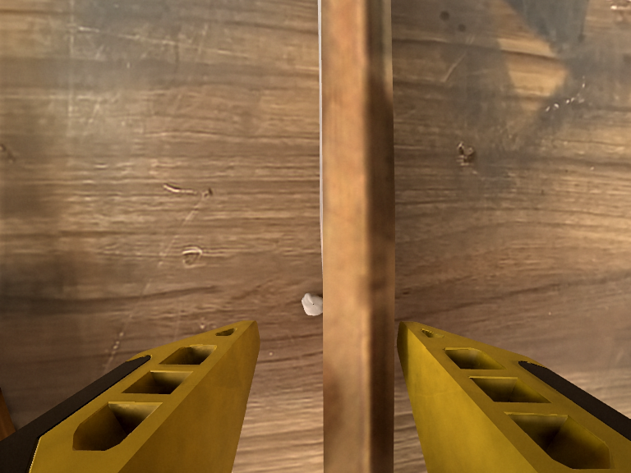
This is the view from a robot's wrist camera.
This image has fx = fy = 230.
The long narrow wooden plank near (352, 388) has a depth from the camera of 7.3 cm.
Pixel (305, 30) sits 17.3 cm from the camera.
Pixel (0, 218) sits 15.4 cm from the camera.
